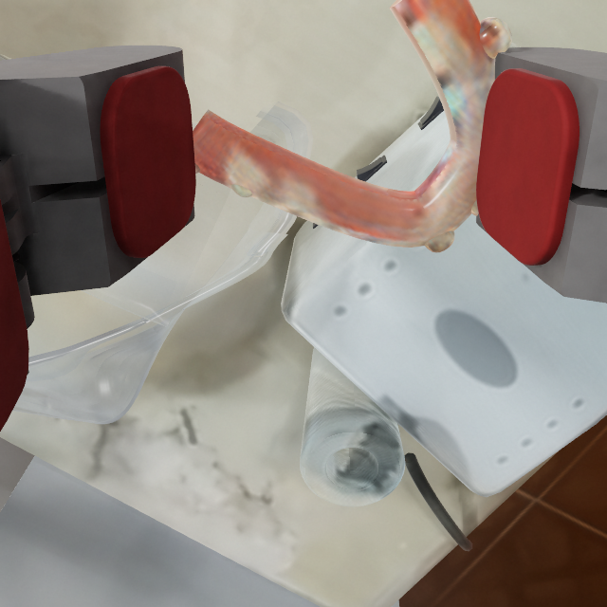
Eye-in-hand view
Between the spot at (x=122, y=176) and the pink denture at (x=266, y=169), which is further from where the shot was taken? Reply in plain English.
As for the pink denture at (x=266, y=169) and the spot at (x=122, y=176), the farther away is the pink denture at (x=266, y=169).
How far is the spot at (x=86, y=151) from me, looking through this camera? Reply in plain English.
The range from the camera to the spot at (x=86, y=151) is 10.4 cm.
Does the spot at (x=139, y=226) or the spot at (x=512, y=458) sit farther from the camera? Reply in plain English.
As for the spot at (x=139, y=226) and the spot at (x=512, y=458), the farther away is the spot at (x=512, y=458).
